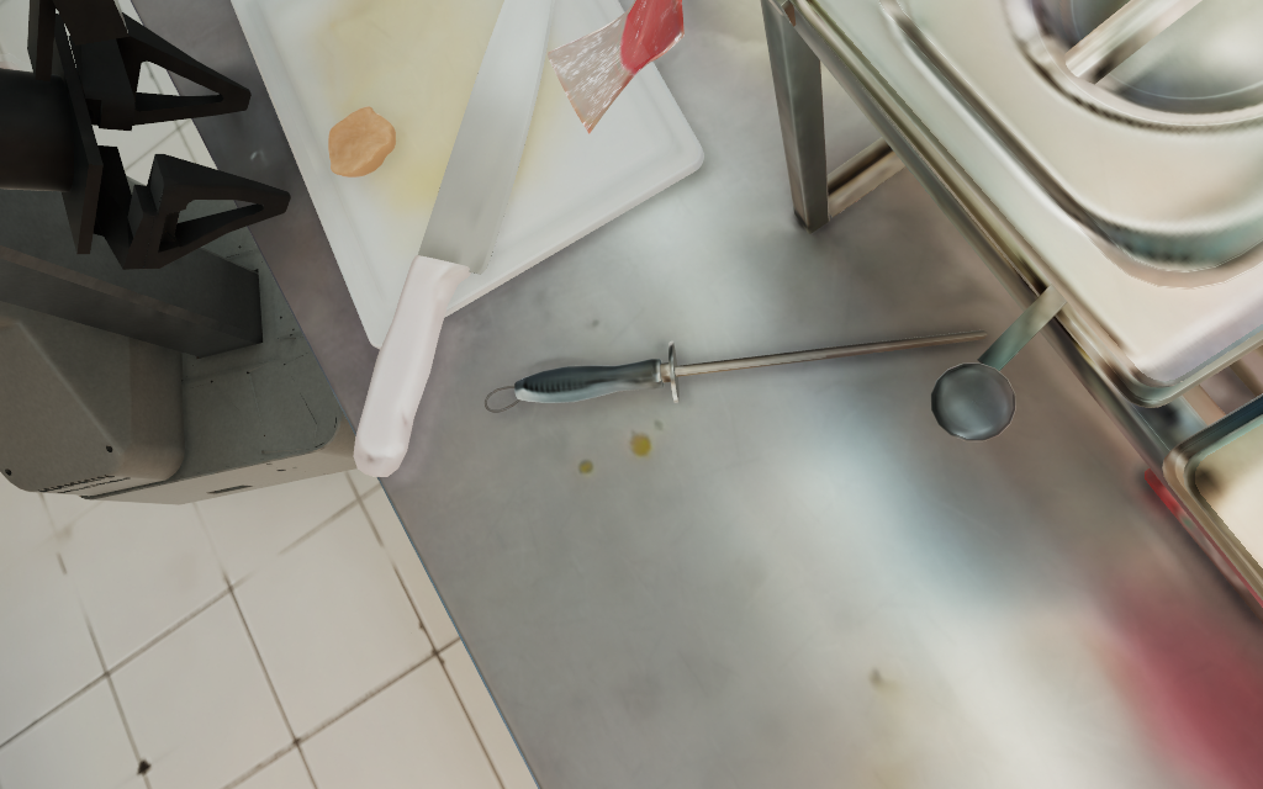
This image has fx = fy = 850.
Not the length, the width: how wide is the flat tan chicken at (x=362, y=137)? About 49 mm.
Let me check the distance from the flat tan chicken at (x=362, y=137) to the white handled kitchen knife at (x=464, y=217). About 96 mm.
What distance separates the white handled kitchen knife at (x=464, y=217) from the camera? About 550 mm.
